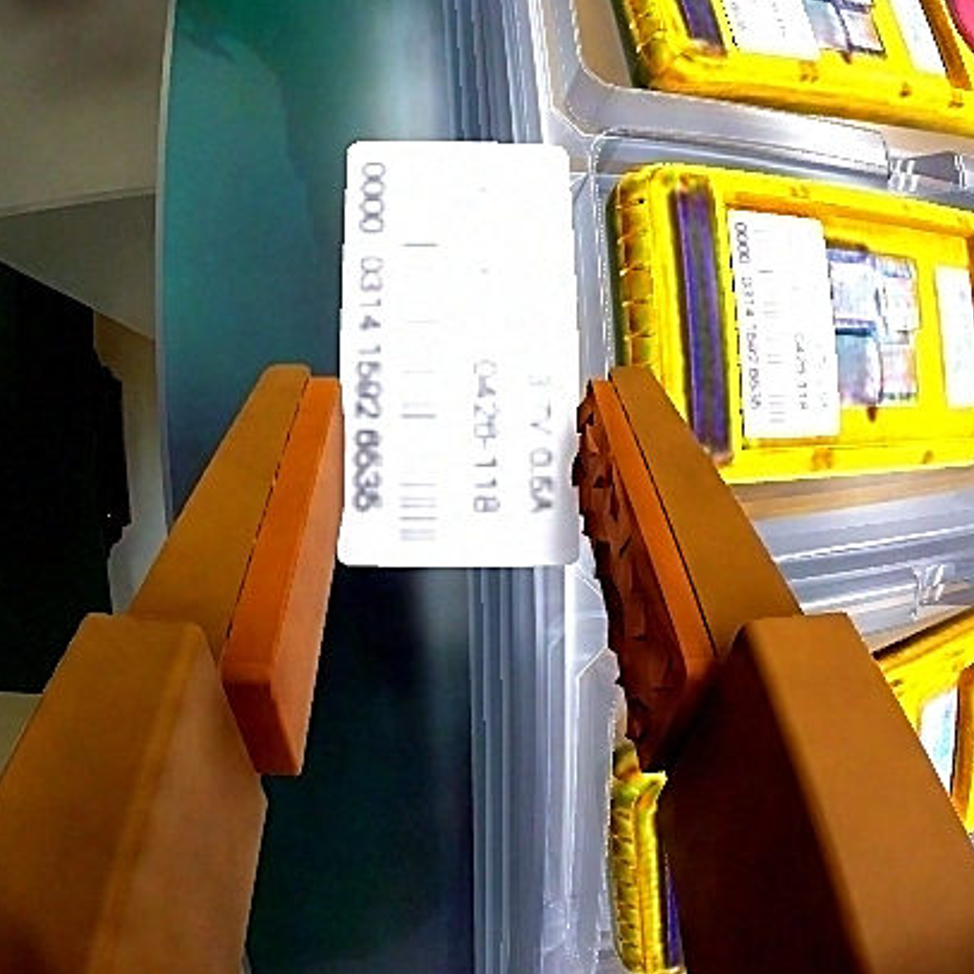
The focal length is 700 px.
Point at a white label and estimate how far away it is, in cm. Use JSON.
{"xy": [494, 305], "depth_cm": 7.0}
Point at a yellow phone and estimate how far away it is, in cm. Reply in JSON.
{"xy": [934, 49], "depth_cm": 13.4}
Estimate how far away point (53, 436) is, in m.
0.63
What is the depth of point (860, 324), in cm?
12.9
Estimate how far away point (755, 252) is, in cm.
12.5
